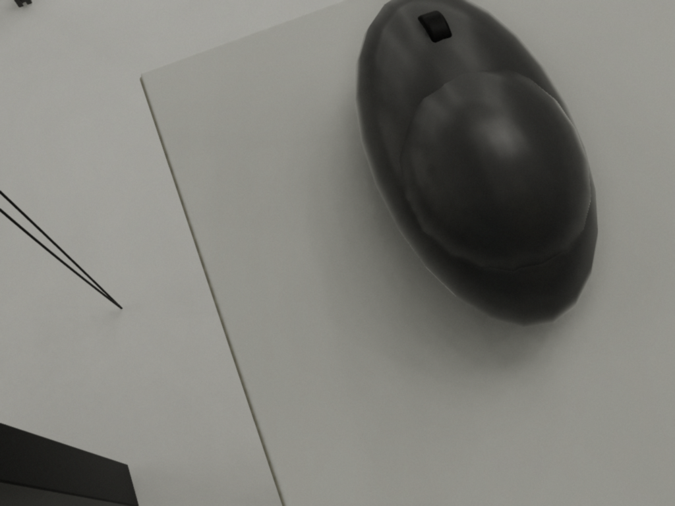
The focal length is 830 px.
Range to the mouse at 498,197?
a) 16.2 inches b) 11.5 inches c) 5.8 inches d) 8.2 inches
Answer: d)
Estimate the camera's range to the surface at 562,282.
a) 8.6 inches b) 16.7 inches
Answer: a)
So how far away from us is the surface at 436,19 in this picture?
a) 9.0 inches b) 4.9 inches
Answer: a)
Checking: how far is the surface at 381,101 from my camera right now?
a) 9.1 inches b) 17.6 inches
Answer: a)
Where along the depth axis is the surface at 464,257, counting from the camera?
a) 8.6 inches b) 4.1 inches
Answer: a)
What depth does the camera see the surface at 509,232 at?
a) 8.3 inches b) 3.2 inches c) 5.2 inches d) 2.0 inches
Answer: a)
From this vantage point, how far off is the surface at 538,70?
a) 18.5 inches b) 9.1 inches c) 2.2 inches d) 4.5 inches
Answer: b)
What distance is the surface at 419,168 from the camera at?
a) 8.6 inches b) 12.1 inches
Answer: a)
